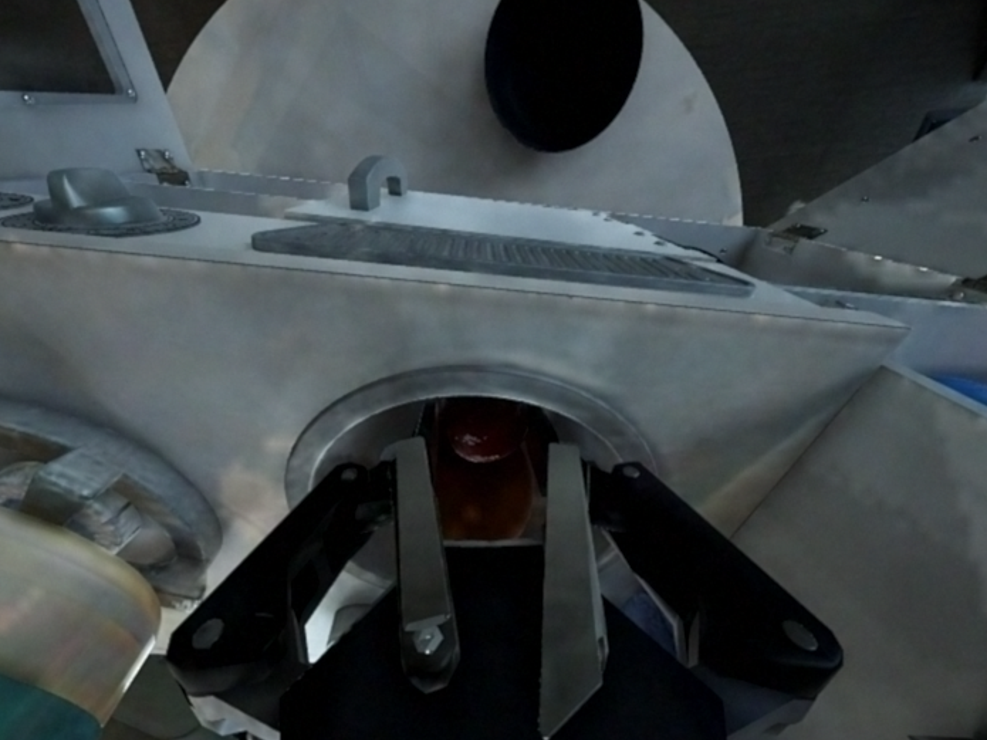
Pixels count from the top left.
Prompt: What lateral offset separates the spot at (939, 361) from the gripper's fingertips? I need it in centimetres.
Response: 28.8 cm to the right.

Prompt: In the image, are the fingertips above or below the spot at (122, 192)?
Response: Below.

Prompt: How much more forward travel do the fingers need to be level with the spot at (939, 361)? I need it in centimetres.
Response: Around 5.0 cm.

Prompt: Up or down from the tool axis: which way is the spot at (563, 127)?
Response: Up.

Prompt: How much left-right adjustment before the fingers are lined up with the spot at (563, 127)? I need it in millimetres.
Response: 118 mm to the right.

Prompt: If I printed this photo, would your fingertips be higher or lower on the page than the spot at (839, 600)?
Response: Higher.

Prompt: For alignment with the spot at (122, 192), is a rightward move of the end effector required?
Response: No.

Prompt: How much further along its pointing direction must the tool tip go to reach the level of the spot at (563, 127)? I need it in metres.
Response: Around 0.382 m.

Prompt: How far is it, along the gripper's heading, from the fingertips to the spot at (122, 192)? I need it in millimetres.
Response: Around 15 mm.

